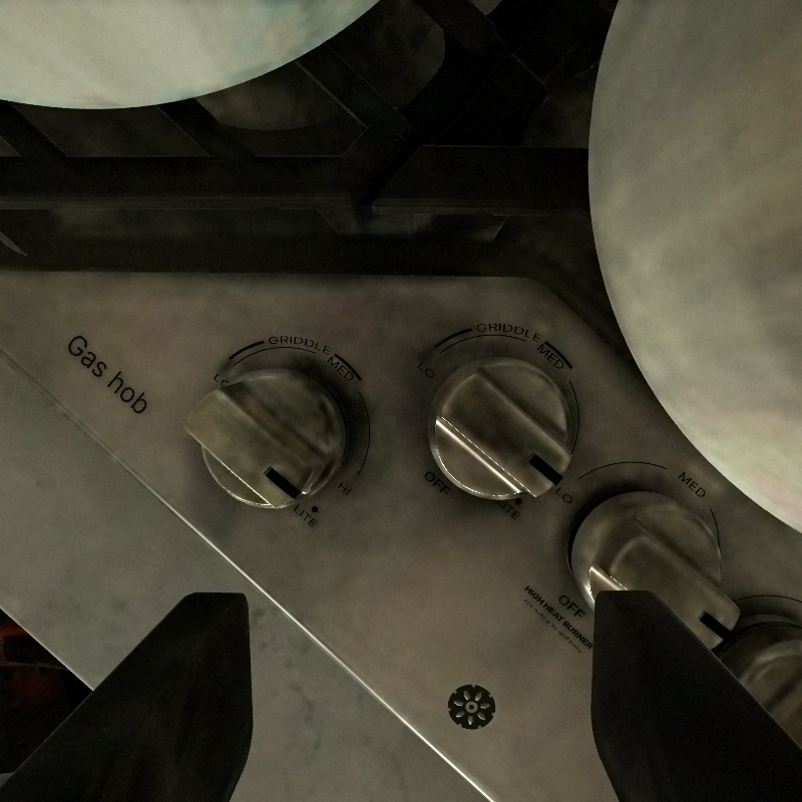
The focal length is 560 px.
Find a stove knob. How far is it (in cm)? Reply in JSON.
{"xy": [509, 405], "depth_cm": 14.6}
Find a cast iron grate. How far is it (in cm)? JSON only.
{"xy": [465, 178], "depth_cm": 15.0}
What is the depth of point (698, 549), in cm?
16.3
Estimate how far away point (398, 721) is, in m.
0.204
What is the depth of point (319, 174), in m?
0.150
